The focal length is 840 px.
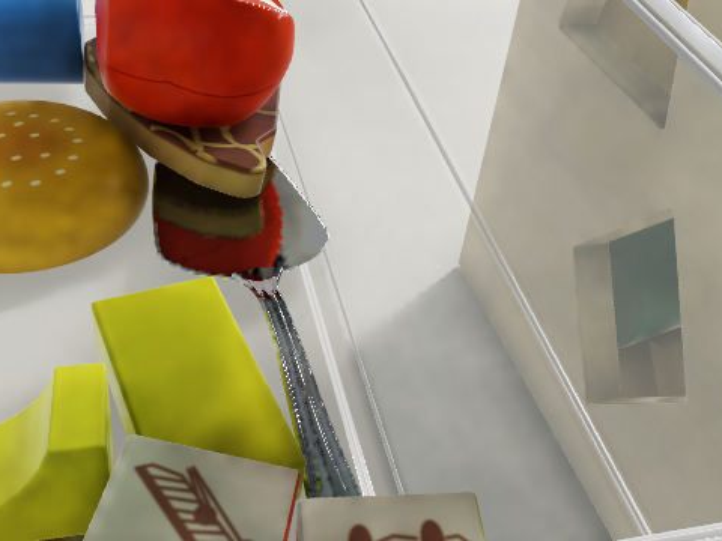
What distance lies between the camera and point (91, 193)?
22.1 centimetres

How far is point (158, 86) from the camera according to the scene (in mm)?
227

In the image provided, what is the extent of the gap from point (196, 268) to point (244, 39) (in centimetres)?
6.4

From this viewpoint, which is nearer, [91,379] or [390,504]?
[390,504]

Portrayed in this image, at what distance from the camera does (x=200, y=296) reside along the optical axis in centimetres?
19.8

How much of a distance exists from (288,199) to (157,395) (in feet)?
0.287

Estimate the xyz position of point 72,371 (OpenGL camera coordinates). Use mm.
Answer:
(-59, -21, -169)

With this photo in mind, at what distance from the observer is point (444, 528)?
13.5 centimetres

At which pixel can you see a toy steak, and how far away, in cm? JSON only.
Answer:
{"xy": [211, 166], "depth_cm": 23.3}

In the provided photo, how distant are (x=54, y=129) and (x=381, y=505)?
0.506 ft

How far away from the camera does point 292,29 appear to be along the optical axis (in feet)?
0.787

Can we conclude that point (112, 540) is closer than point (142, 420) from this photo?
Yes

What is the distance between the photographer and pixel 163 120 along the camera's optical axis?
240 mm

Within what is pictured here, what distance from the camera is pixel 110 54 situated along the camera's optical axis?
22.4 centimetres

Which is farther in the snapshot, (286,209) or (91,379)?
(286,209)

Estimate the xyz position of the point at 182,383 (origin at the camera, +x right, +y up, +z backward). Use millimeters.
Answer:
(-38, -24, -178)

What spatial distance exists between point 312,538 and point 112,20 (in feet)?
0.496

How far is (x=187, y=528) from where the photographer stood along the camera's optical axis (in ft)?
0.423
